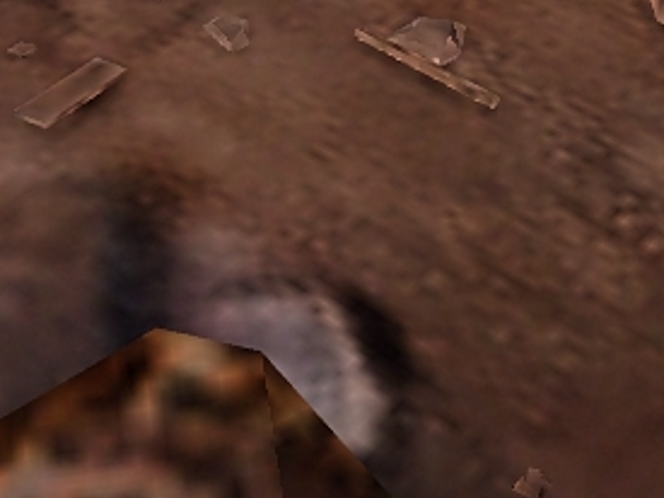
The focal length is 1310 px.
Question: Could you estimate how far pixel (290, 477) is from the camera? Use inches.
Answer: 5.6 in

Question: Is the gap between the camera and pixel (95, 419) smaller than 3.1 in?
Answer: no

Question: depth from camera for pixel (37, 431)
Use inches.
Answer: 5.7 in

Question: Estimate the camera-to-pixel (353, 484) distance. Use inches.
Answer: 5.5 in

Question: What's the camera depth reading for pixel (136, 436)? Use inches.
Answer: 5.7 in

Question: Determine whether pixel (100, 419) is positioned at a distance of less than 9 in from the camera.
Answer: yes

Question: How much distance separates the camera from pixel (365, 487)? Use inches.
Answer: 5.5 in

